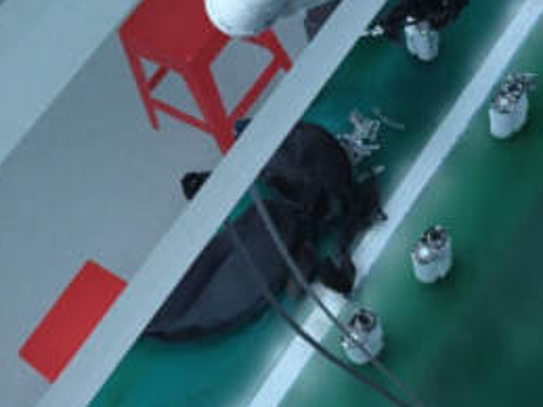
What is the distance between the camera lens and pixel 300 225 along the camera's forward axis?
1.279 metres

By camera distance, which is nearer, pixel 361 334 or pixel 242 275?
pixel 361 334

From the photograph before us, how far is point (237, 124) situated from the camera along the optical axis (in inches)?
55.10

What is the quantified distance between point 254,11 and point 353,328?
490 mm

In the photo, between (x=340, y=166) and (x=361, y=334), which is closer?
(x=361, y=334)

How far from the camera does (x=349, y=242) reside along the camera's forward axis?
50.75 inches

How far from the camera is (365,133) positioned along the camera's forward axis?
1400 millimetres

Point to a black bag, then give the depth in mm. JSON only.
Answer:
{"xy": [315, 168], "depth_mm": 1309}

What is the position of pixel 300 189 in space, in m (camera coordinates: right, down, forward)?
(0.050, -0.023, 1.308)

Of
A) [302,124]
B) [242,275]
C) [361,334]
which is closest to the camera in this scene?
[361,334]

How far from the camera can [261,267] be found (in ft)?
4.133

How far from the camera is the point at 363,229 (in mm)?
1298

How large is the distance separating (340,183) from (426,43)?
1.073 ft

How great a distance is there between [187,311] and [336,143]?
0.391 metres

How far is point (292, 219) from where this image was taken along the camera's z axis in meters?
1.298

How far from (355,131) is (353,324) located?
41.6 centimetres

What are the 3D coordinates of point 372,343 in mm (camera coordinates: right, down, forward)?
(152, 212, 1141)

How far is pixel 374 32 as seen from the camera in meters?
1.513
